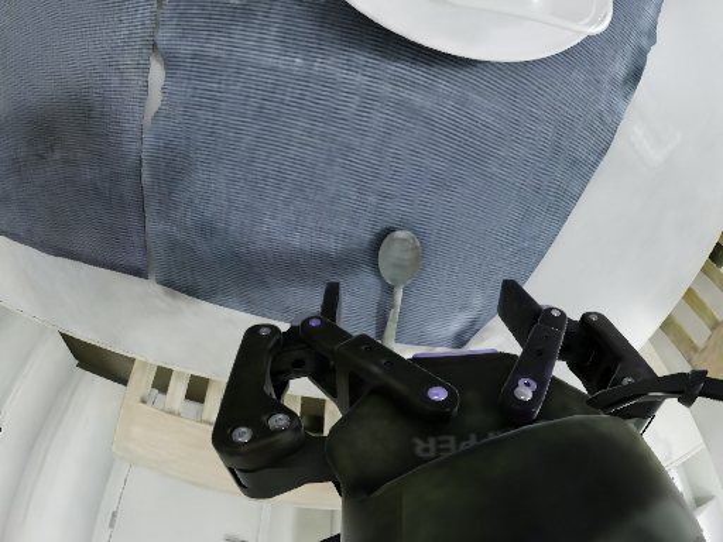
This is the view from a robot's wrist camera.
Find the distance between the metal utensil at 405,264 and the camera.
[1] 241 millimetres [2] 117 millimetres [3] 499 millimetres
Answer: 1
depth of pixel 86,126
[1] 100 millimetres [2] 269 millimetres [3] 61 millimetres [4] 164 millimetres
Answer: 4
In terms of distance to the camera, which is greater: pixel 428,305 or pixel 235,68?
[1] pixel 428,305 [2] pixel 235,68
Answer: 1
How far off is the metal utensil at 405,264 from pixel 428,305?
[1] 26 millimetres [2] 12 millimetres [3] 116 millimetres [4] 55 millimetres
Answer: 4
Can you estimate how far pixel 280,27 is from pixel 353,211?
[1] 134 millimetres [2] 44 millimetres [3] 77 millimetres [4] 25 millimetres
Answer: 1
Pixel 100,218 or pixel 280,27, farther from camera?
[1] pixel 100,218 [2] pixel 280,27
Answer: 1
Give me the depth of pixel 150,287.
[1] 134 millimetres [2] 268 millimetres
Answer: 2
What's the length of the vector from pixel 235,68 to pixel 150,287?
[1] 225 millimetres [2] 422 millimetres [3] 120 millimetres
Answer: 1
